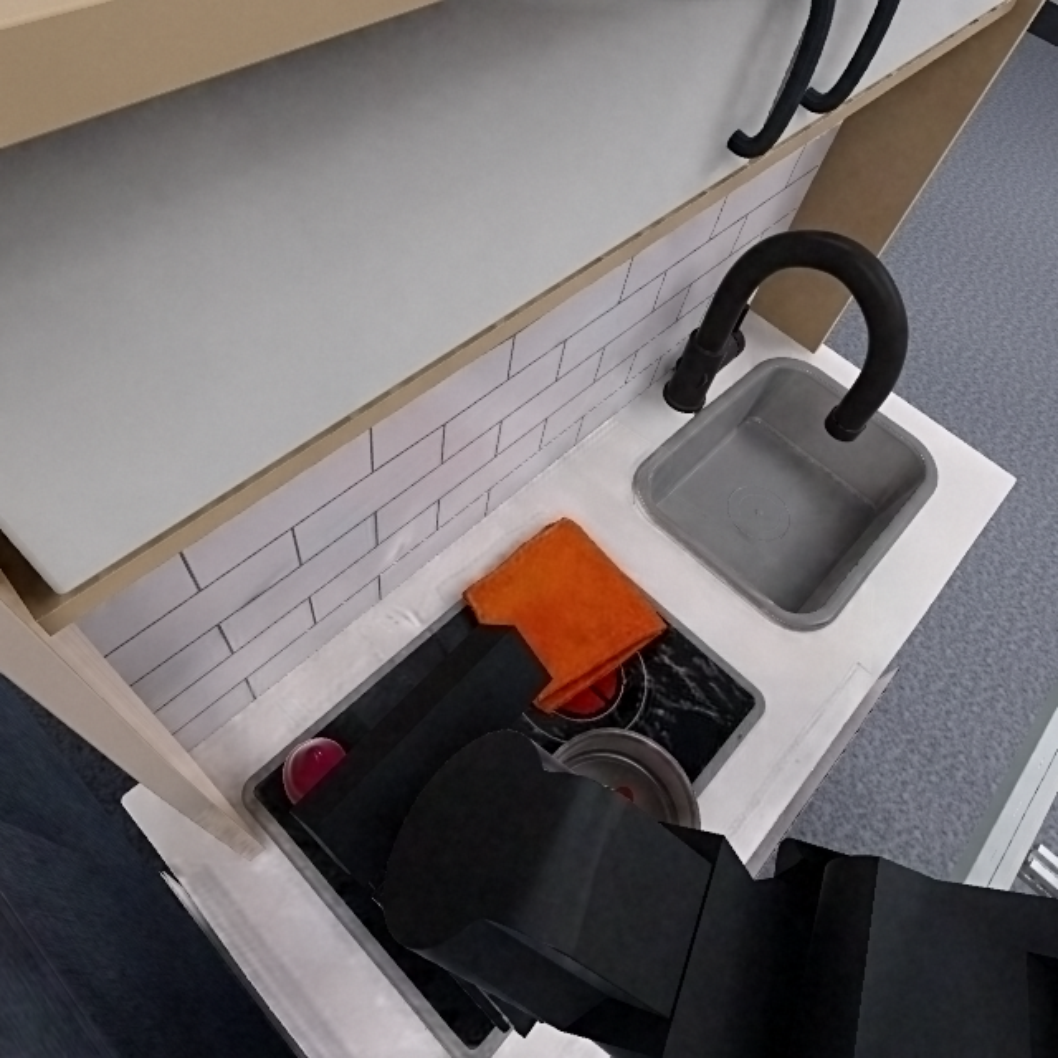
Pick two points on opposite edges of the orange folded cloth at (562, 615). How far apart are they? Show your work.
True size ≈ 10.5 cm
Endpoints: (514, 550), (607, 674)
Size in pixels = √((607 − 514)² + (674 − 550)²) = 155 px
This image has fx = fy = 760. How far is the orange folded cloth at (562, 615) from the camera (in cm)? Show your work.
Distance = focal length × true size / size in pixels = 760 × 10.5 / 155 = 51.5 cm
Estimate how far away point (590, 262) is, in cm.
26.4
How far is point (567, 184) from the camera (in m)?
0.219
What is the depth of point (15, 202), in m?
0.111
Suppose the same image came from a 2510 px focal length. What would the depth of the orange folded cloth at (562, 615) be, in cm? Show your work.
Distance = focal length × true size / size in pixels = 2510 × 10.5 / 155 = 170.0 cm
